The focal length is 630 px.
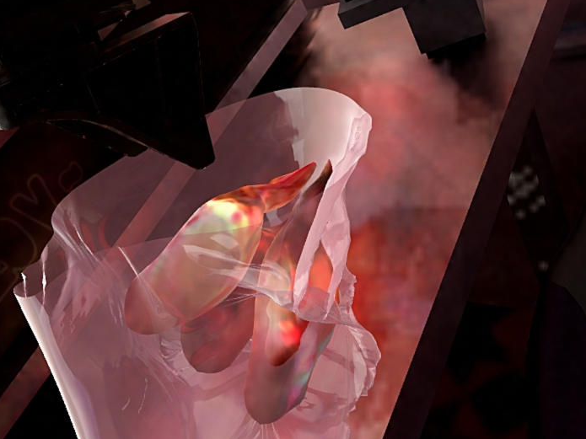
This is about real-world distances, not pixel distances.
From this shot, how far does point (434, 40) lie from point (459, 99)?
0.070 metres

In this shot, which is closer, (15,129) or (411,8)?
(15,129)

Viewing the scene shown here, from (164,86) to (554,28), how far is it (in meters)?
0.374

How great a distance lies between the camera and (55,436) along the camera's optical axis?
16.85 inches

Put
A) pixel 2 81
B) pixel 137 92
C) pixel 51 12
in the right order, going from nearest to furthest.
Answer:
pixel 2 81
pixel 51 12
pixel 137 92

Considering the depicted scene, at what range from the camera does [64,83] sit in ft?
0.829

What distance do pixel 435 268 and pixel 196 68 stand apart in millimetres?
185

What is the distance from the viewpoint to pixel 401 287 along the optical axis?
15.01 inches

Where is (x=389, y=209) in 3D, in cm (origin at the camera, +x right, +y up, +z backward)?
(6.5, 0.7, -43.3)

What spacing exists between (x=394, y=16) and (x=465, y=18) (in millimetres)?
126

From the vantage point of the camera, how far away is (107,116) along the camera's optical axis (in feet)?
0.876

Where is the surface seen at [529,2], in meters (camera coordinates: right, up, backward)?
(0.191, 0.175, -0.526)

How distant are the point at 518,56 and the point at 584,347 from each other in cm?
30.5

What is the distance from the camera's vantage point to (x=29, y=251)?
0.449m

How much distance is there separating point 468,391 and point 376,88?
0.818 meters

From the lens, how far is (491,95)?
18.39 inches

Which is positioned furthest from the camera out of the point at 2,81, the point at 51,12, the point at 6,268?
the point at 6,268

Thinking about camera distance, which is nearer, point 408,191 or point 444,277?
point 444,277

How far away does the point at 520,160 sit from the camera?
25.81 inches

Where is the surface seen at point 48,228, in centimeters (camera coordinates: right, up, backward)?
(-18.5, -0.7, -46.1)

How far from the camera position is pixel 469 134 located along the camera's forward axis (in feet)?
1.473

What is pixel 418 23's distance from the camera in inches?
20.16

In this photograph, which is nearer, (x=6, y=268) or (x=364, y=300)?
(x=364, y=300)
